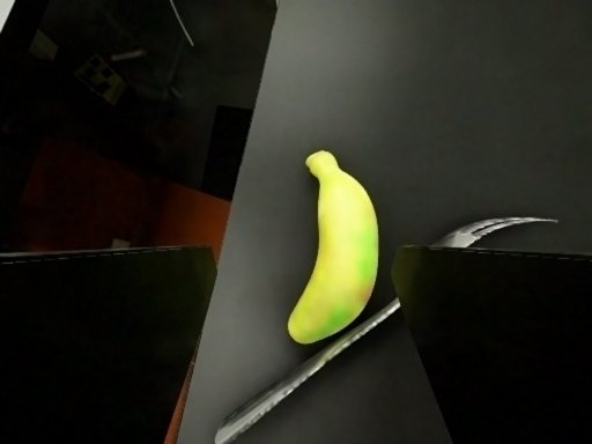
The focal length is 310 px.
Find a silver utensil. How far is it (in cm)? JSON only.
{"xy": [282, 390], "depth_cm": 13.5}
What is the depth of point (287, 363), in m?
0.152
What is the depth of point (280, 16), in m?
0.198
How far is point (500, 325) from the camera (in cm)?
4.7
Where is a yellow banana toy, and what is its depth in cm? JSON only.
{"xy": [347, 290], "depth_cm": 13.2}
